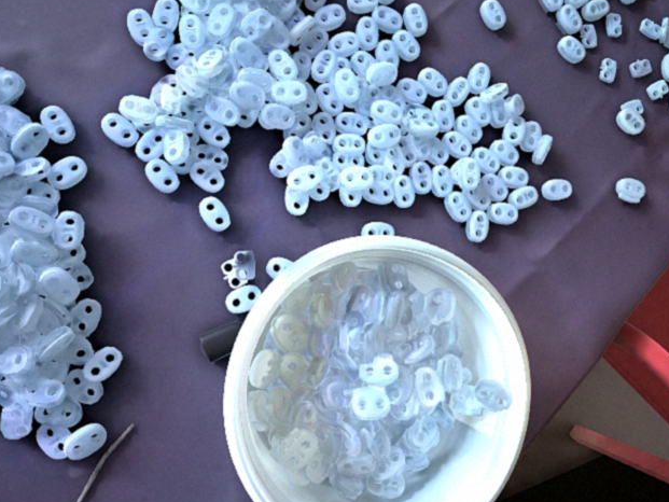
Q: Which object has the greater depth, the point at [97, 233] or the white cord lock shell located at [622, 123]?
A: the white cord lock shell located at [622, 123]
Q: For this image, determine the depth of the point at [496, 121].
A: 15 in
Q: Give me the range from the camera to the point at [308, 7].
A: 14 in
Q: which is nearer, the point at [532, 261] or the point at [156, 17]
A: the point at [156, 17]
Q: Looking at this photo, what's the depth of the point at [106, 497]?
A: 12 in
